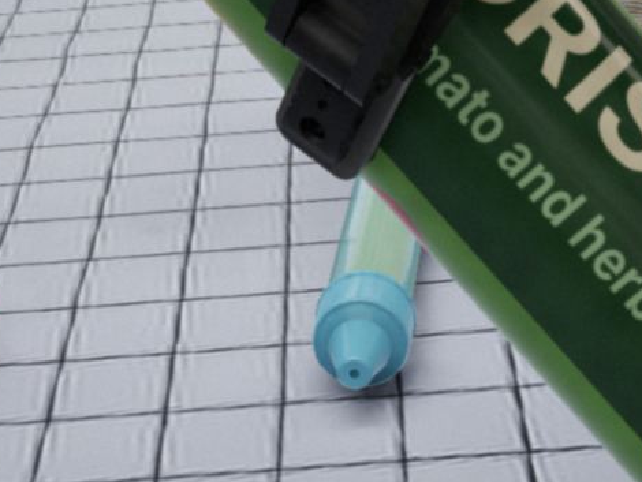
Input: What is the depth value of the point at (481, 163)? Give it in inches. Leave out the unit.
Output: 18.4
Input: What distance is the point at (552, 291) from the camera at? Give it in inches. Leave out the unit.
Output: 18.6
Input: How far from the camera would you say the point at (495, 73) is? Give it in inches. Leave out the unit.
Output: 18.3
